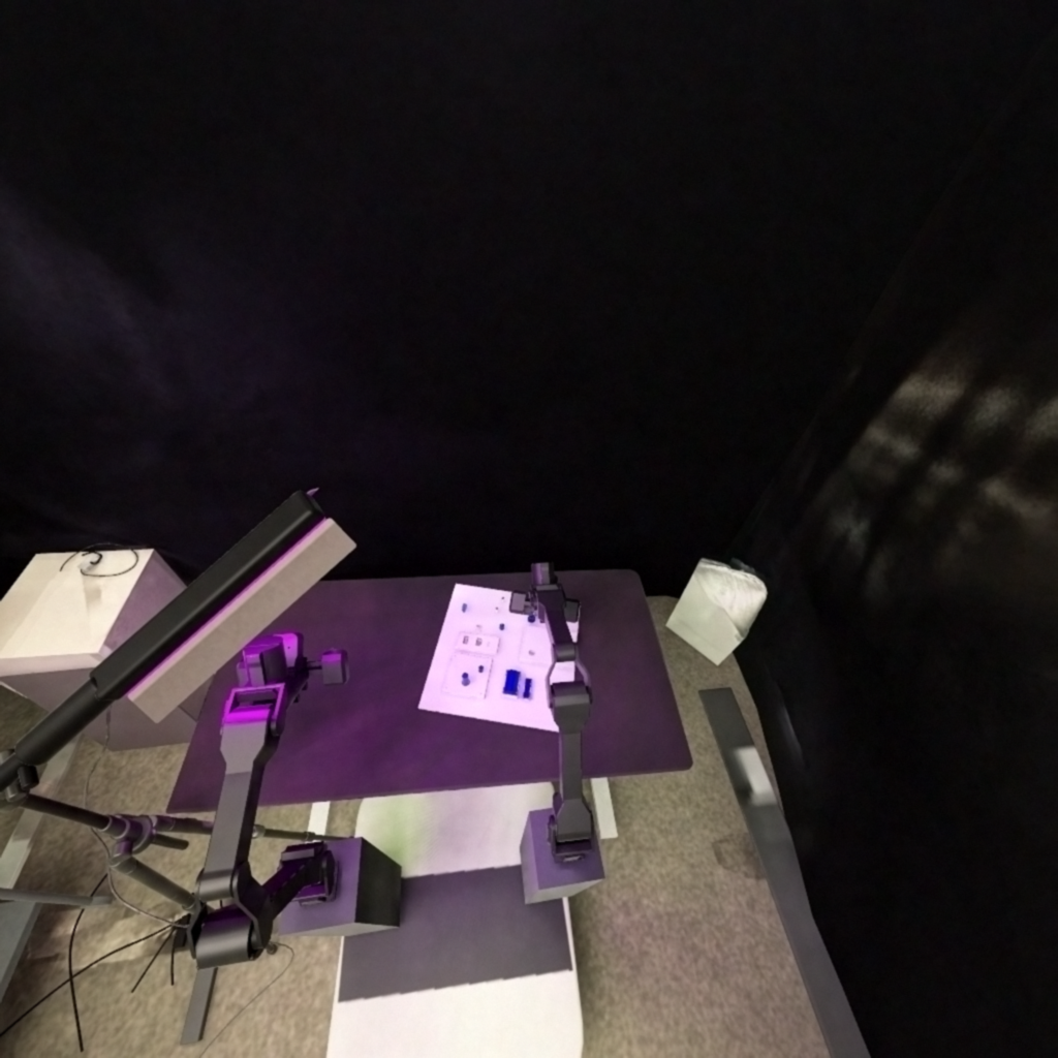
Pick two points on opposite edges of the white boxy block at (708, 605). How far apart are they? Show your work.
True size: about 31.8 cm
Edge pixels: (683, 592), (749, 627)
Size in the image = sqrt((749 - 683)^2 + (627 - 592)^2) = 75 px
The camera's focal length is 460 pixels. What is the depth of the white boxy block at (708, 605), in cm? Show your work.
Depth = focal length * true size / size in the image = 460 * 31.8 / 75 = 195.0 cm
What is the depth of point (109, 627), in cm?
148.2
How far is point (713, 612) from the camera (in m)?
2.09
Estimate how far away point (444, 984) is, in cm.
122.9
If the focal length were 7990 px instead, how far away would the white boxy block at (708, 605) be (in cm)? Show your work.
Depth = focal length * true size / size in the image = 7990 * 31.8 / 75 = 3387.8 cm
